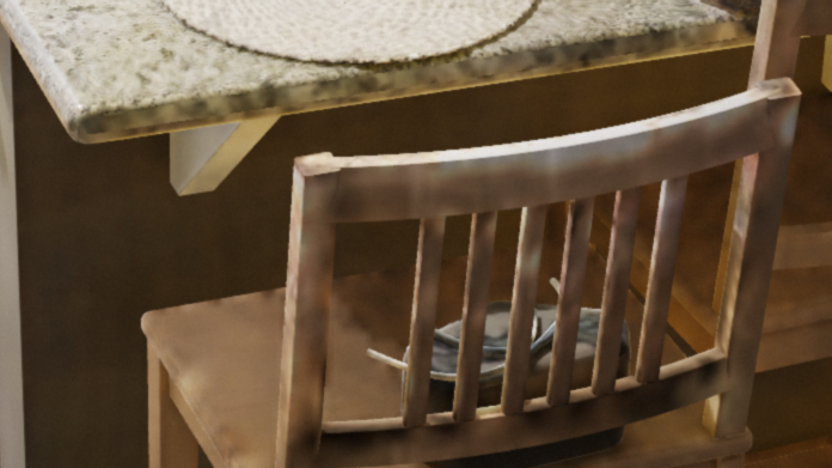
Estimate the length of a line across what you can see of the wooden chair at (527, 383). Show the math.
Physical span ≈ 60.9 cm
Endpoints: (148, 383), (752, 383)
Span in the image = 752 − 148 = 604 px
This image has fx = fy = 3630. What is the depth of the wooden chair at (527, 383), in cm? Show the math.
Distance = focal length × physical span / span in the image = 3630 × 60.9 / 604 = 366.0 cm
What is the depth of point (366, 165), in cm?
304.1
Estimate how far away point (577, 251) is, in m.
3.158
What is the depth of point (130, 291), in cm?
384.1
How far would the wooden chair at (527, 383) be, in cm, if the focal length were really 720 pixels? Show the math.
Distance = focal length × physical span / span in the image = 720 × 60.9 / 604 = 72.6 cm
